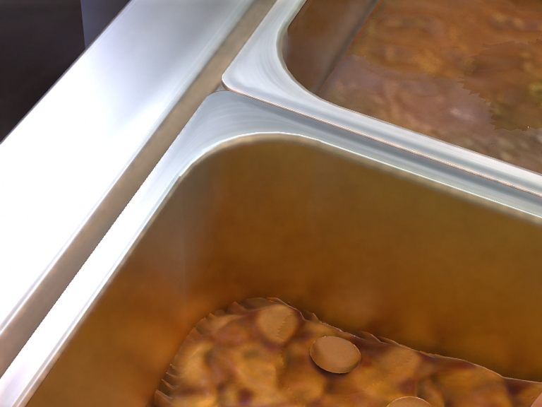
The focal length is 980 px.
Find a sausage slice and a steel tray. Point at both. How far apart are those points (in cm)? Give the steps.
Sausage slice: pixel (343, 353), depth ≈ 53.4 cm
Steel tray: pixel (255, 75), depth ≈ 50.0 cm
Difference in the image plane ≈ 15.4 cm
Depth difference = 53.4 − 50.0 = 3.4 cm
Distance = √(difference in the image plane² + depth difference²) = √(15.4² + 3.4²) = 15.8 cm
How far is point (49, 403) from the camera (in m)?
0.39
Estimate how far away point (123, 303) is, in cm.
43.3
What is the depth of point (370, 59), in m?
0.67
